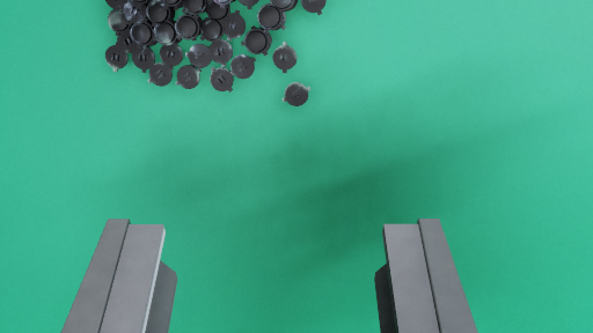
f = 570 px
What distance is the spot at pixel (78, 303) from the camera at (cm)? Digits only.

10.8

From where the camera stands, is the spot at pixel (71, 318) or the spot at pixel (126, 35) closer?

spot at pixel (71, 318)

How far away does the spot at pixel (241, 16) sit from the point where this was shot (cm)? Digits only.

26.2

Determine whether the spot at pixel (220, 21) or the spot at pixel (416, 265) is closer to the camera.

spot at pixel (416, 265)

depth from camera for the spot at pixel (180, 2)
Use cm. Digits only.

25.3

Say how far the spot at pixel (220, 21) is from the spot at pixel (126, 35). Use cm. Digits only.

4.7

Measure the straight-line distance from the spot at pixel (180, 2) to the spot at pixel (71, 318). Use cm. Digits only.

17.8

